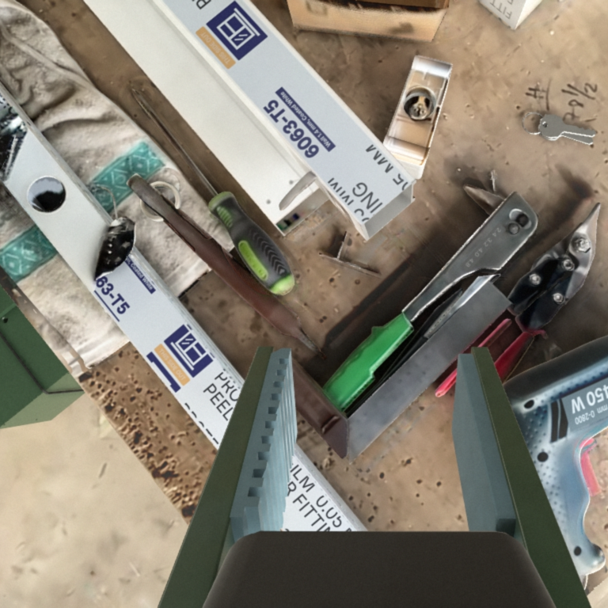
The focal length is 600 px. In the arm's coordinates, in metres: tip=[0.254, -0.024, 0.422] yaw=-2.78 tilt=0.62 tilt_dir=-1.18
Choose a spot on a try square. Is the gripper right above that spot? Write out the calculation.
Try square: at (425, 364)
Spot straight below the gripper: (379, 371)
Offset right in the image ~ 0.041 m
Offset up in the image ~ 0.007 m
Image right, in the arm's axes = (cos(yaw), sin(yaw)) = (cos(-2.78), sin(-2.78)) = (-0.935, -0.354)
Image up, in the arm's axes = (-sin(yaw), cos(yaw)) = (0.354, -0.935)
Move = offset right * image right + offset up * image up = 0.041 * (-0.935, -0.354) + 0.007 * (0.354, -0.935) = (-0.036, -0.021) m
New position = tip + move = (0.254, -0.024) + (-0.036, -0.021) = (0.218, -0.045) m
Distance to move = sqrt((-0.036)**2 + (-0.021)**2) = 0.042 m
Lined up (within 0.02 m)? 0.042 >= 0.02, so no
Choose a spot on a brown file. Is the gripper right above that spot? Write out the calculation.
Brown file: at (264, 300)
Spot straight below the gripper: (379, 371)
Offset right in the image ~ -0.107 m
Offset up in the image ~ 0.065 m
Image right, in the arm's axes = (cos(yaw), sin(yaw)) = (cos(-2.78), sin(-2.78)) = (-0.935, -0.354)
Image up, in the arm's axes = (-sin(yaw), cos(yaw)) = (0.354, -0.935)
Move = offset right * image right + offset up * image up = -0.107 * (-0.935, -0.354) + 0.065 * (0.354, -0.935) = (0.123, -0.023) m
New position = tip + move = (0.254, -0.024) + (0.123, -0.023) = (0.377, -0.047) m
Distance to move = sqrt(0.123**2 + (-0.023)**2) = 0.125 m
Lined up (within 0.02 m)? 0.125 >= 0.02, so no
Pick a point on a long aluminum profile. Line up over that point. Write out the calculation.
Long aluminum profile: at (267, 58)
Spot straight below the gripper: (379, 371)
Offset right in the image ~ -0.085 m
Offset up in the image ~ 0.236 m
Image right, in the arm's axes = (cos(yaw), sin(yaw)) = (cos(-2.78), sin(-2.78)) = (-0.935, -0.354)
Image up, in the arm's axes = (-sin(yaw), cos(yaw)) = (0.354, -0.935)
Move = offset right * image right + offset up * image up = -0.085 * (-0.935, -0.354) + 0.236 * (0.354, -0.935) = (0.163, -0.191) m
New position = tip + move = (0.254, -0.024) + (0.163, -0.191) = (0.417, -0.215) m
Distance to move = sqrt(0.163**2 + (-0.191)**2) = 0.251 m
Lined up before moving (within 0.02 m)? 0.251 >= 0.02, so no
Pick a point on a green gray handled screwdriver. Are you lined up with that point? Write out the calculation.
Green gray handled screwdriver: at (274, 270)
Spot straight below the gripper: (379, 371)
Offset right in the image ~ -0.094 m
Offset up in the image ~ 0.090 m
Image right, in the arm's axes = (cos(yaw), sin(yaw)) = (cos(-2.78), sin(-2.78)) = (-0.935, -0.354)
Image up, in the arm's axes = (-sin(yaw), cos(yaw)) = (0.354, -0.935)
Move = offset right * image right + offset up * image up = -0.094 * (-0.935, -0.354) + 0.090 * (0.354, -0.935) = (0.120, -0.051) m
New position = tip + move = (0.254, -0.024) + (0.120, -0.051) = (0.374, -0.075) m
Distance to move = sqrt(0.120**2 + (-0.051)**2) = 0.130 m
Lined up (within 0.02 m)? 0.130 >= 0.02, so no
